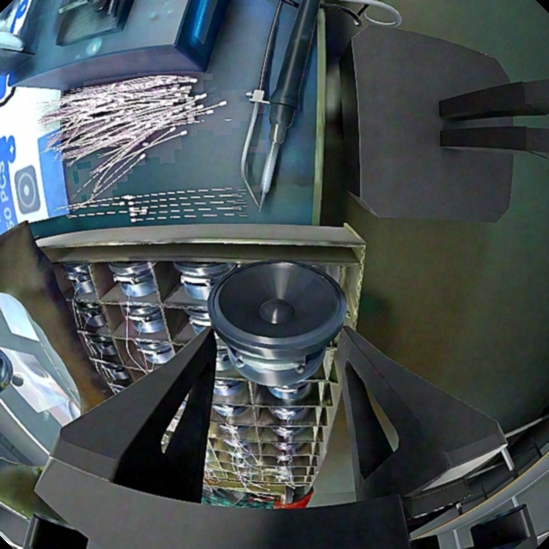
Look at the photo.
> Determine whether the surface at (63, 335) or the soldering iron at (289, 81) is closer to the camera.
The soldering iron at (289, 81)
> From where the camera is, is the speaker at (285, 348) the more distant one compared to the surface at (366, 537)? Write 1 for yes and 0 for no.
1
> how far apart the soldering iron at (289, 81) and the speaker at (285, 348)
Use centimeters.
19.2 cm
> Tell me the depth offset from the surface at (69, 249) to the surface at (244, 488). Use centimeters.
16.9 cm
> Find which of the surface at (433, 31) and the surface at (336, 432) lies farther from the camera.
The surface at (336, 432)
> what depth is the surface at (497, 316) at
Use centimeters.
112.4 cm
